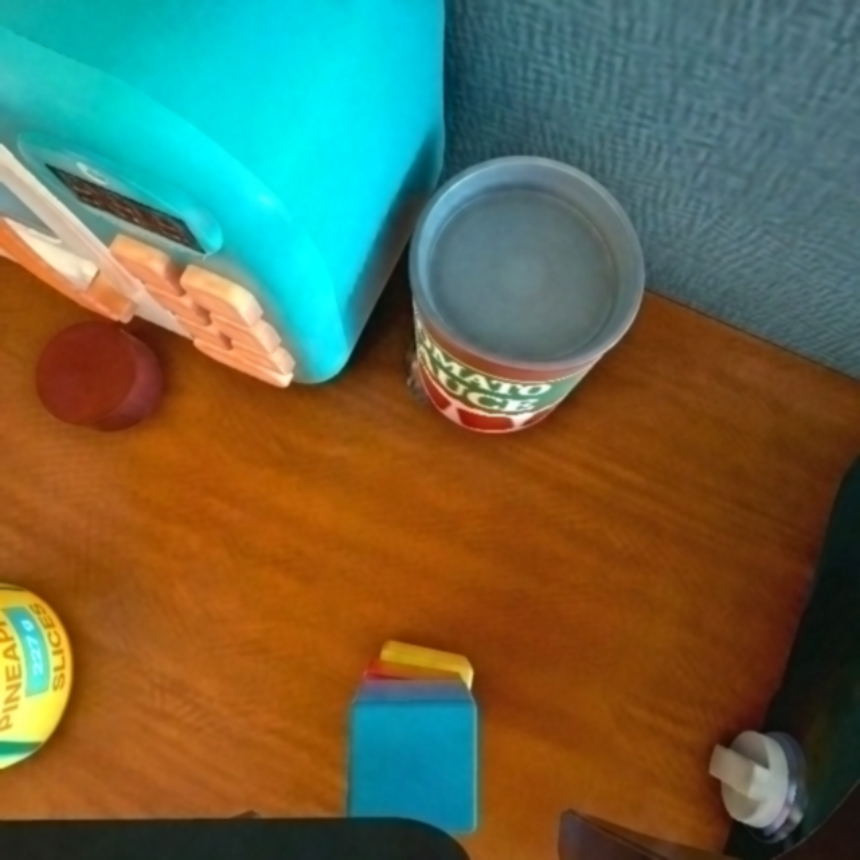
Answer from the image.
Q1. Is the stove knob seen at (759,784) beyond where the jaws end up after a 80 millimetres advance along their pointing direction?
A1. no

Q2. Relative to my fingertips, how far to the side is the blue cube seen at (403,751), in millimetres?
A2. 2 to the left

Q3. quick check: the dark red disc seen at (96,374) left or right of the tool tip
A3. left

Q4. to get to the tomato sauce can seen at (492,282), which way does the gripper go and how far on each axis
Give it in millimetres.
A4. 25 to the right, then 108 up, then 92 forward

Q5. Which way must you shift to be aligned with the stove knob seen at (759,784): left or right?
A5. right

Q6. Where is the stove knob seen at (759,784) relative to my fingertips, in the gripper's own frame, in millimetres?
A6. 111 to the right, then 45 down, then 51 forward

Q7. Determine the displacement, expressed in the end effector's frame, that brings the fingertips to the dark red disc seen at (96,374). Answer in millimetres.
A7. 118 to the left, then 71 up, then 132 forward

